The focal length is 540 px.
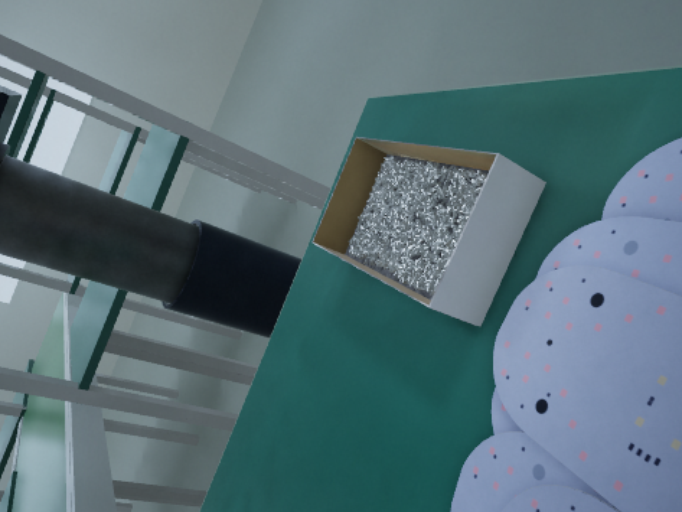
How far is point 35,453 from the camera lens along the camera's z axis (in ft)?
5.727

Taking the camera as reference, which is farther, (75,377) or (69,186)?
(75,377)

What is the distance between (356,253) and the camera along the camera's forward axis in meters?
0.462

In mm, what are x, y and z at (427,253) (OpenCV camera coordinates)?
(60, -2, 379)

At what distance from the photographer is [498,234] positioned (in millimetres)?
324

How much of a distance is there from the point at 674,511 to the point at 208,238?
2.462ft

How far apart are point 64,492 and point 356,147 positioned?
1141 millimetres

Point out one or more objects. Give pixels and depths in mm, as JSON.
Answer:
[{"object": "white cardboard screw box", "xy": [457, 294], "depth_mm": 322}]

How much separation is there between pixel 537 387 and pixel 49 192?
0.710 meters

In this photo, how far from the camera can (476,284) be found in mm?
326

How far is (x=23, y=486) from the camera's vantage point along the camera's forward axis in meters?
1.715

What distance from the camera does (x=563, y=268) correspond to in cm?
29.0

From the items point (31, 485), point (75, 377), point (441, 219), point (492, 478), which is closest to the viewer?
point (492, 478)

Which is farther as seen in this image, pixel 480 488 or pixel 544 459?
pixel 480 488

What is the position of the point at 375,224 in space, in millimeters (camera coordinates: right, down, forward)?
(29, -26, 451)

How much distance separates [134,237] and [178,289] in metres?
0.105

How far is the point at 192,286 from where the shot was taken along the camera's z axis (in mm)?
846

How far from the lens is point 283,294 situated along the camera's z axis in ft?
3.014
